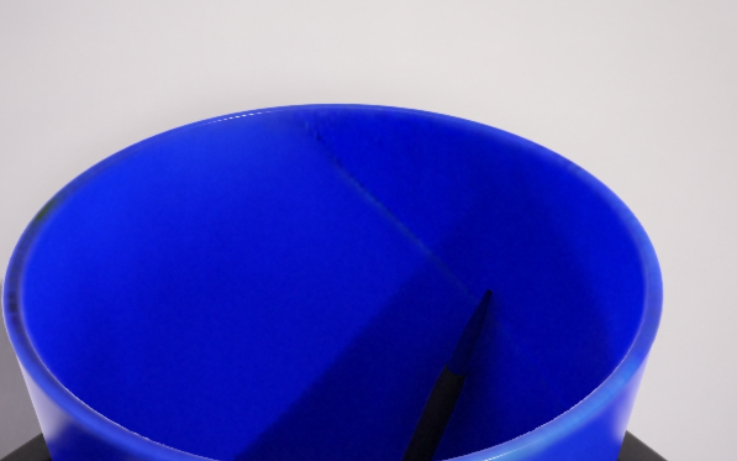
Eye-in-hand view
1. Depth-wise, the surface at 231,314 or the surface at 549,182: which comes first?
the surface at 549,182
2. How far away does the surface at 525,272 sit from the point where this was shot, in centimeters?
about 11.3 cm
3. Looking at this photo, what's the depth of the screwdriver near 467,344, in centimeters?
about 12.2 cm
4. In terms of distance from the camera, does the surface at 478,229 exceed the surface at 416,409? Answer yes or no.
no
5. which one is more distant the surface at 446,435 or the surface at 178,189
the surface at 446,435
